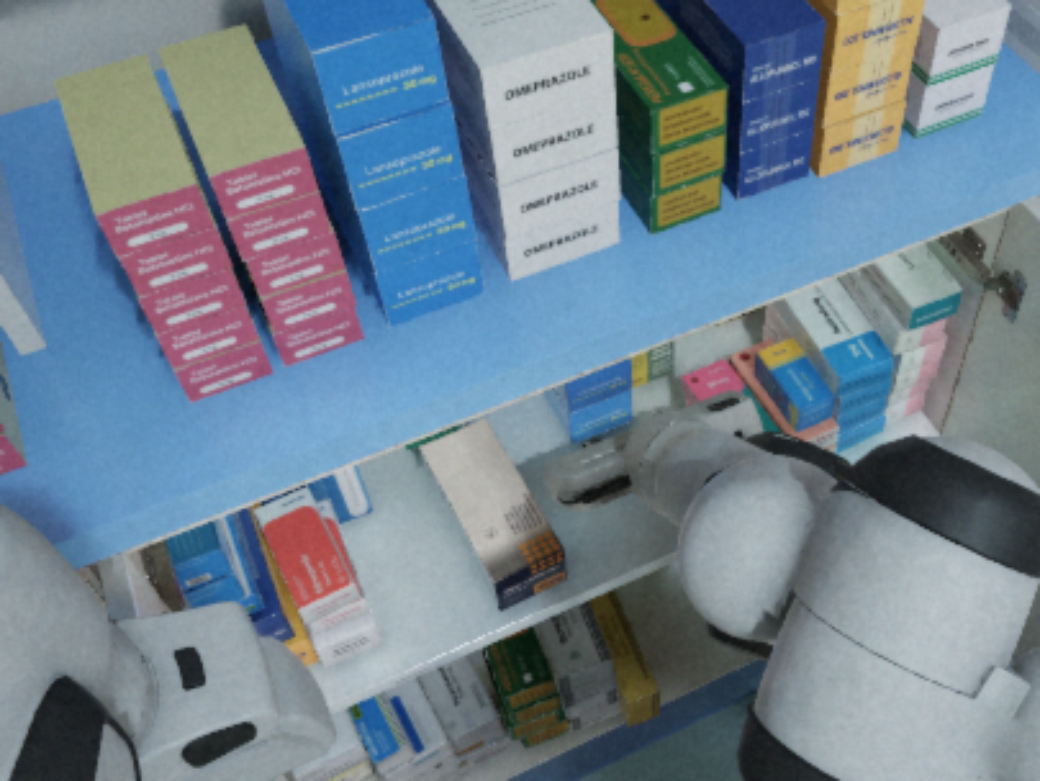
the beige box near (x=527, y=540)_width (millimetres): 86
the beige box near (x=527, y=540) length estimate (millimetres): 195
